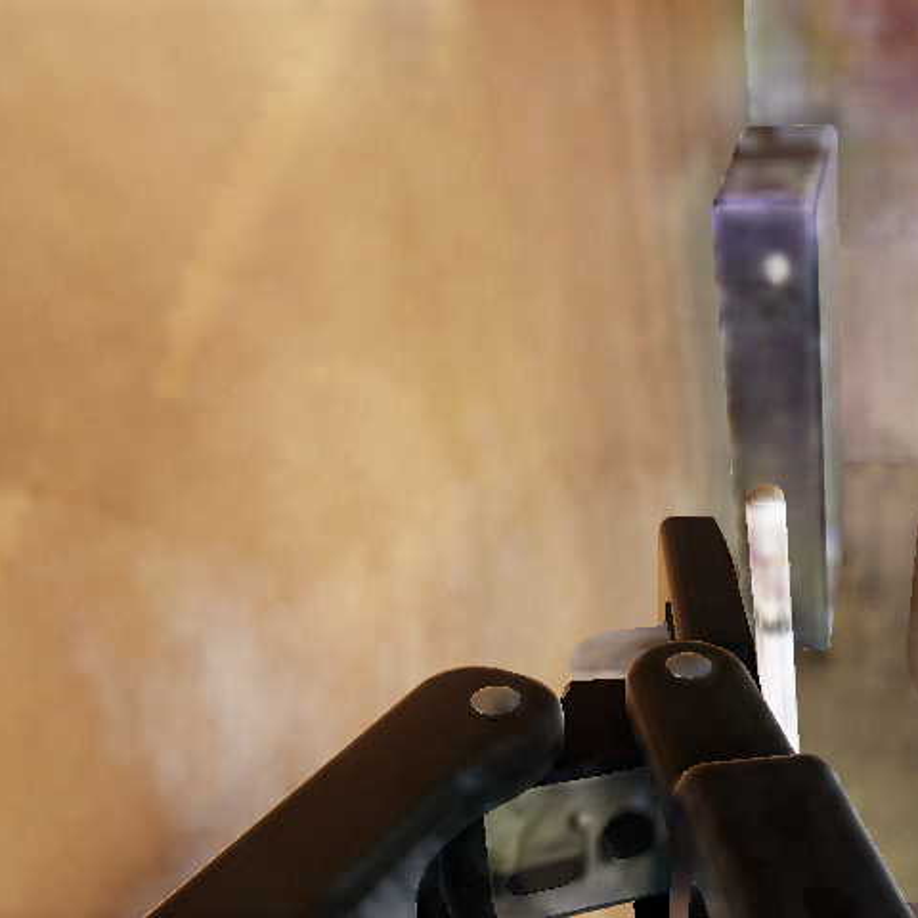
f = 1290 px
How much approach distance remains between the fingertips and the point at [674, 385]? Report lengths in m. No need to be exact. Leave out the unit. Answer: 0.11
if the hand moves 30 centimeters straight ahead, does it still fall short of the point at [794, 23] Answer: No
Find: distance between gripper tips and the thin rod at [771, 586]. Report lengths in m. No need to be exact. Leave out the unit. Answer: 0.01
